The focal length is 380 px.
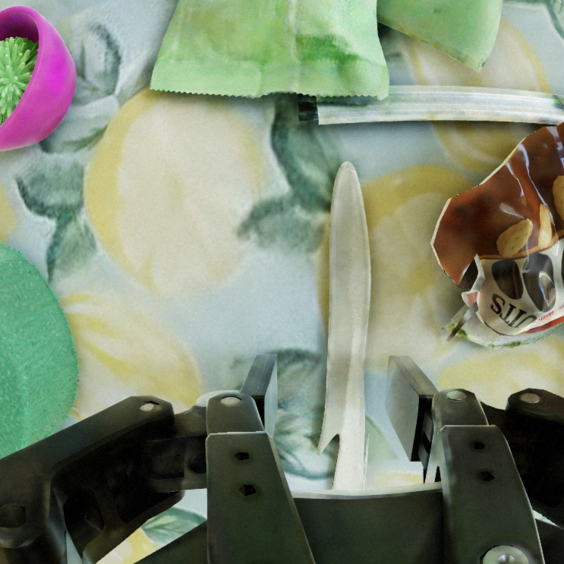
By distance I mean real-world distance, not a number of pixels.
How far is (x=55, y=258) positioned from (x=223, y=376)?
0.283ft

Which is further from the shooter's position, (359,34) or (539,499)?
(359,34)

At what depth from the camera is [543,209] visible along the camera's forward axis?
0.093 metres

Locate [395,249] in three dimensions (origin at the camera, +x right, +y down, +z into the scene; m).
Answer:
(0.040, -0.011, 0.130)

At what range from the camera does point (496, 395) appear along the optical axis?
0.136 m

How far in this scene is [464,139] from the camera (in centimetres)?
12.2

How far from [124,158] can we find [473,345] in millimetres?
153

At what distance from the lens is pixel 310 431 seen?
0.471 ft

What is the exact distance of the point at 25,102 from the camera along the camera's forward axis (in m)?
0.099

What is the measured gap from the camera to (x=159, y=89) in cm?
12.2

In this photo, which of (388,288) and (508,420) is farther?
(388,288)

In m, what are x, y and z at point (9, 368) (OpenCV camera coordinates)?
(-0.098, 0.032, 0.110)

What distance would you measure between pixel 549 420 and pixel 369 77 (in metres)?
0.109

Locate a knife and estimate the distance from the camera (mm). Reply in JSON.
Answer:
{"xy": [352, 261], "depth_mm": 129}

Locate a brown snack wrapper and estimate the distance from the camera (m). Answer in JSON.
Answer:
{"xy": [488, 242], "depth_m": 0.098}

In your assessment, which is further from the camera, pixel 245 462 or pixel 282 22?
pixel 282 22

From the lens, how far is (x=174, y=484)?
7.9cm

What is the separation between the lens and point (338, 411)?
0.138 m
